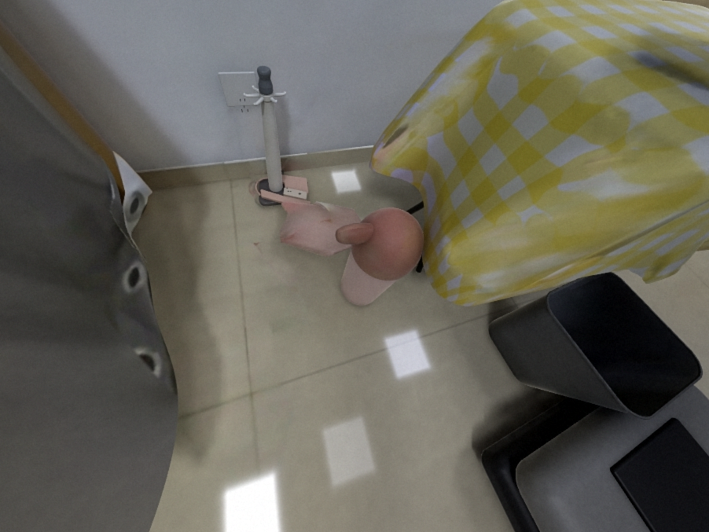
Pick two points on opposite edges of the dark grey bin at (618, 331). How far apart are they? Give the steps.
True size ~ 28.0 cm
Opposite edges: (552, 392), (645, 302)
Size in pixels = sqrt((645 - 552)**2 + (392 - 302)**2) = 129 px
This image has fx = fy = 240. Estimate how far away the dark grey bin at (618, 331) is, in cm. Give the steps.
Depth = focal length * true size / size in pixels = 240 * 28.0 / 129 = 52.1 cm
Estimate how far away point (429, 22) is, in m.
0.621
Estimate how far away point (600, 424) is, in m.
0.455
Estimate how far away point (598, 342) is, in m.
0.592
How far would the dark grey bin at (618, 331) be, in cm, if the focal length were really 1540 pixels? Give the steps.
Depth = focal length * true size / size in pixels = 1540 * 28.0 / 129 = 334.3 cm
